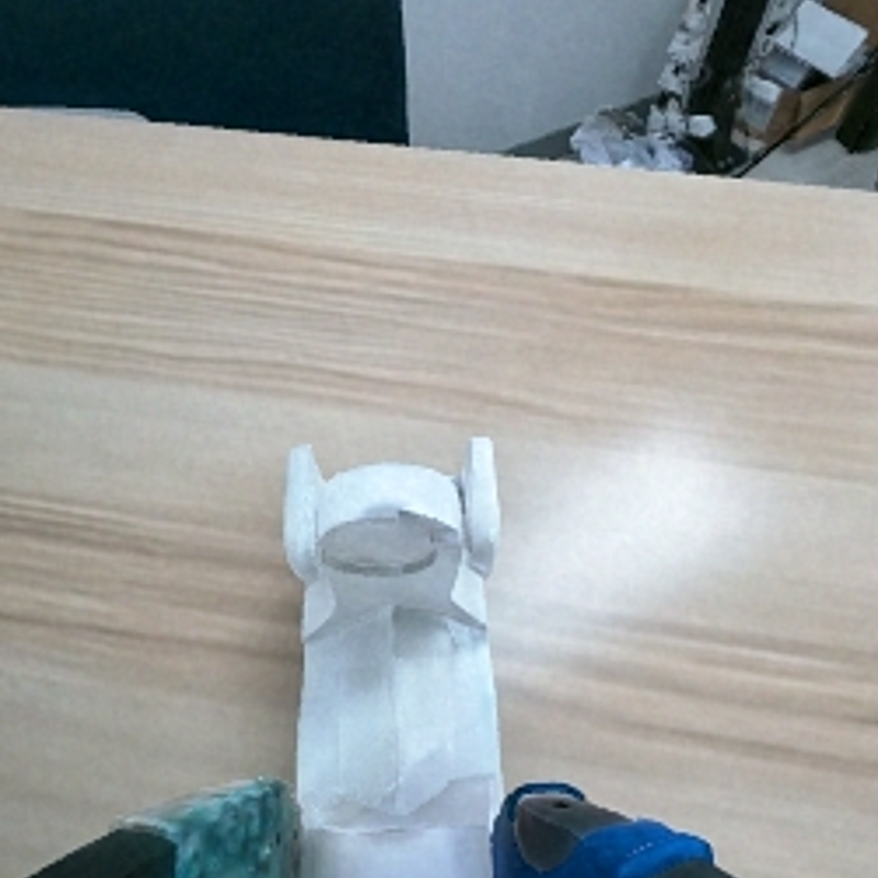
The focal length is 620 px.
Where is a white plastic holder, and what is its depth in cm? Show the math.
Position in the image: (386, 645)
Opposite edges: (301, 693), (493, 686)
Span in pixels = √((493 − 301)² + (693 − 686)²) = 192 px
Actual span ≈ 3.7 cm
Depth = focal length × actual span ÷ span in pixels = 620 × 3.7 ÷ 192 = 11.9 cm
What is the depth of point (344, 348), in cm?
22.2
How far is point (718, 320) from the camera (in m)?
0.228
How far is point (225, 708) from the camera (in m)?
0.157
